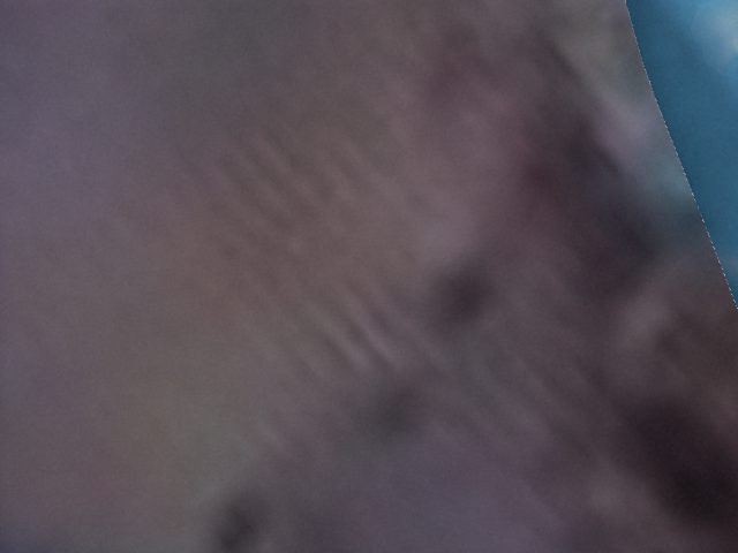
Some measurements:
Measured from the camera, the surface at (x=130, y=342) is 69 mm away.
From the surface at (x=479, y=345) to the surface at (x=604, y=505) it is 18 mm.
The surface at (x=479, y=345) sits 70 mm from the camera.
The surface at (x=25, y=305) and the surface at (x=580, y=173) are 46 mm apart.
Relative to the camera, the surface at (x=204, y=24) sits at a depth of 67 mm.
